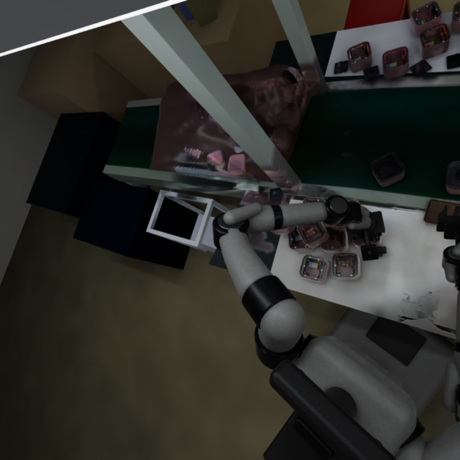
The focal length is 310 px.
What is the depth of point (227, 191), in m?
1.461
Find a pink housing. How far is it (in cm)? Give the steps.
Position in the image: (319, 267)
Opposite edges: (300, 265), (327, 271)
Size in the image = sqrt((327 - 300)^2 + (271 - 265)^2) = 28 px
Real size ≈ 9.2 cm
Distance = focal length * real size / size in the image = 310 * 9.2 / 28 = 101.9 cm
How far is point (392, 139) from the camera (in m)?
1.093
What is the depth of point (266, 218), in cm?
74.6
